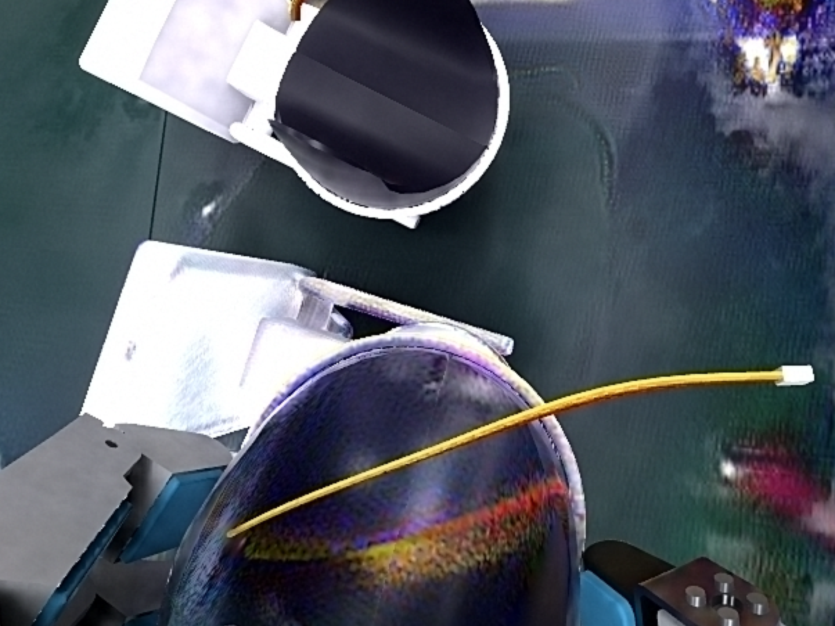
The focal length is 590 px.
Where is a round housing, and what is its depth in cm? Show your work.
Location: (405, 79)
Opposite edges: (307, 185), (477, 15)
Size in the image = sqrt((477 - 307)^2 + (185 - 15)^2) = 240 px
True size ≈ 10.9 cm
Depth = focal length * true size / size in the image = 590 * 10.9 / 240 = 26.8 cm
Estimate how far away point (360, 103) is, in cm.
27.3
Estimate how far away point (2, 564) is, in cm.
8.8
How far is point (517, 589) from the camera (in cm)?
15.4
